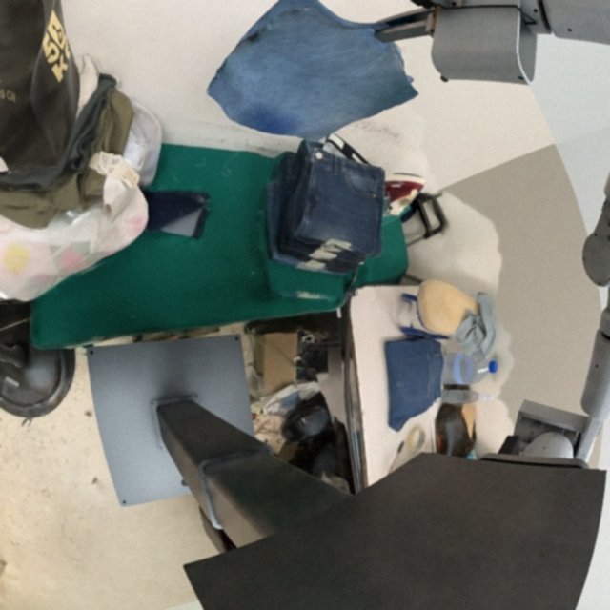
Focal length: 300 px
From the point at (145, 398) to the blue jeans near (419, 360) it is ninety-two centimetres.
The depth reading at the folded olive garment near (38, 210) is twenty-nine centimetres.
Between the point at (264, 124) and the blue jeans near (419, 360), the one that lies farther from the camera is the blue jeans near (419, 360).
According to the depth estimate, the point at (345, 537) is nineteen centimetres from the camera.
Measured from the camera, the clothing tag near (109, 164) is thirty-five centimetres away.
